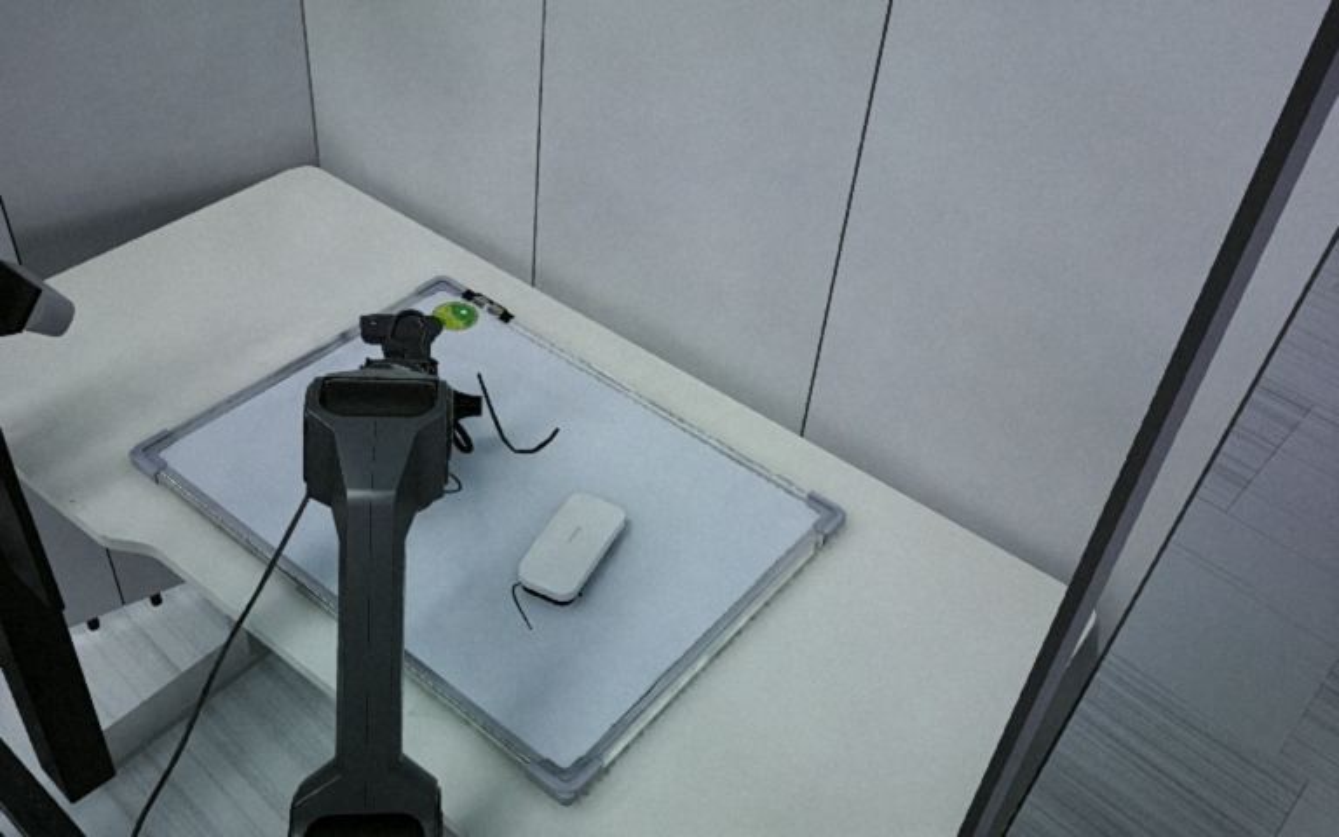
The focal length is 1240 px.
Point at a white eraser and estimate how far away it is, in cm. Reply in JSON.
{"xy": [560, 541], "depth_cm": 119.2}
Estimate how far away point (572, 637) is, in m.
1.15
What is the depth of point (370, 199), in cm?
167.4
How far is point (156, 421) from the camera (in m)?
1.32
